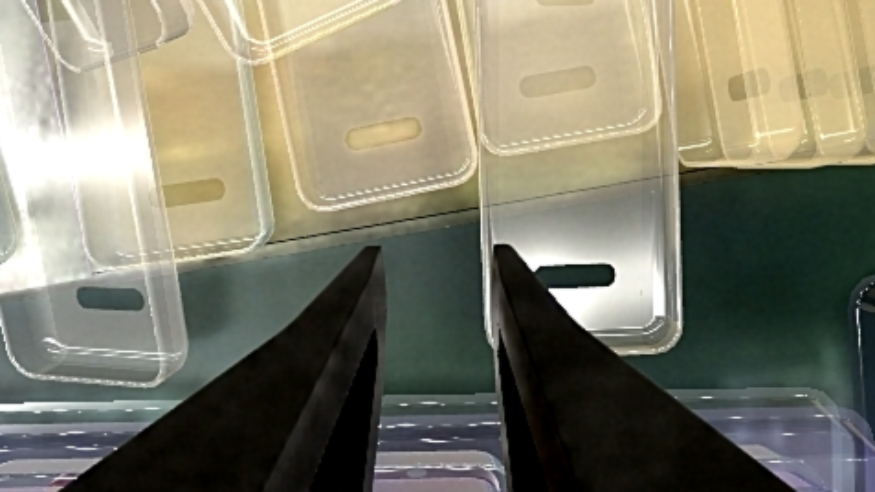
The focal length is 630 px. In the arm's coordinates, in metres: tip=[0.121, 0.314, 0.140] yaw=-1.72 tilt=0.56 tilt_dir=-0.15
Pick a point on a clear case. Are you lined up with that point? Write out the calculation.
Clear case: pixel (55, 208)
Spot straight below the gripper: (445, 228)
Gap right in the image ≈ -0.112 m
Gap up in the image ≈ 0.010 m
Image right, in the arm's axes = (cos(yaw), sin(yaw)) = (cos(-1.72), sin(-1.72)) = (-0.149, -0.989)
Image up, in the arm's axes = (-sin(yaw), cos(yaw)) = (0.989, -0.149)
Move = gap right * image right + gap up * image up = -0.112 * (-0.149, -0.989) + 0.010 * (0.989, -0.149) = (0.027, 0.109) m
Goal = tip + move = (0.121, 0.314) + (0.027, 0.109) = (0.148, 0.423) m
Length of the move = sqrt(0.027^2 + 0.109^2) = 0.112 m
Lined up (within 0.02 m)? 0.112 >= 0.02, so no
